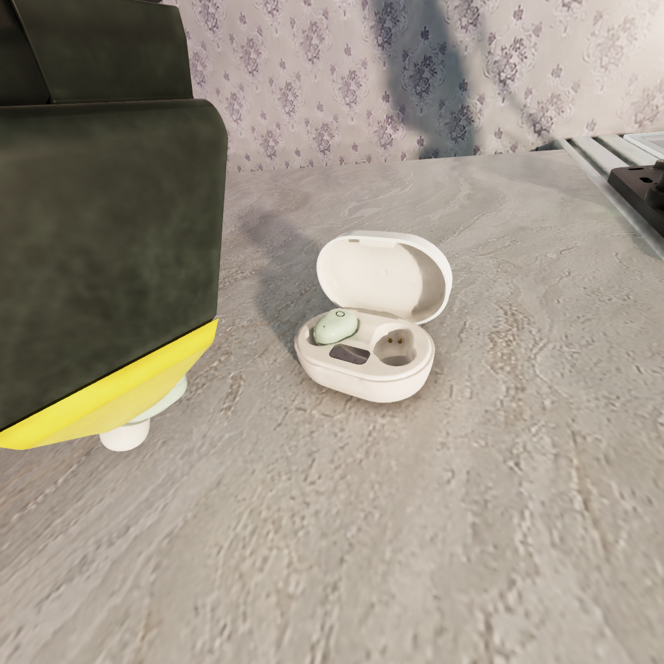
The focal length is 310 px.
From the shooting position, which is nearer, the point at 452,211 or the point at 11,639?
the point at 11,639

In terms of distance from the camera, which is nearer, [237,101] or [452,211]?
[452,211]

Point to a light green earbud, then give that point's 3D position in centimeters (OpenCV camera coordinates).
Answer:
[329,331], at (-0.1, 0.0, 12.8)

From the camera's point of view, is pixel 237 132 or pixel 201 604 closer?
pixel 201 604

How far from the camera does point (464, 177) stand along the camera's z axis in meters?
0.357

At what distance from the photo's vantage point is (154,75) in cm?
4.5

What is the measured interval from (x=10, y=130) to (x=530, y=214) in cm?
30.2

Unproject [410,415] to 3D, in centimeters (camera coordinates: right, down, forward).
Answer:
(3.0, 3.2, 11.8)

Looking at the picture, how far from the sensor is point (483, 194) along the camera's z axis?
303 millimetres

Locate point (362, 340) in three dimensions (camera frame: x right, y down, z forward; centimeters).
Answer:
(1.3, 0.4, 12.9)

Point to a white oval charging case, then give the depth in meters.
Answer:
[387,277], 0.140 meters

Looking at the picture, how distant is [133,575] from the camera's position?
0.292 feet

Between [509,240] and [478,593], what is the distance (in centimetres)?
21.4

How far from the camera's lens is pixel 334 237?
26.9 cm

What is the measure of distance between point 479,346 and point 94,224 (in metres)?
0.143

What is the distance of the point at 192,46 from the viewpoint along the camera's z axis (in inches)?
21.63

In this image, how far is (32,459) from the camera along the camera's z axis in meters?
0.126

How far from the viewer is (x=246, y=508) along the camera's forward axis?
0.099 m

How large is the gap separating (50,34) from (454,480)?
0.124m
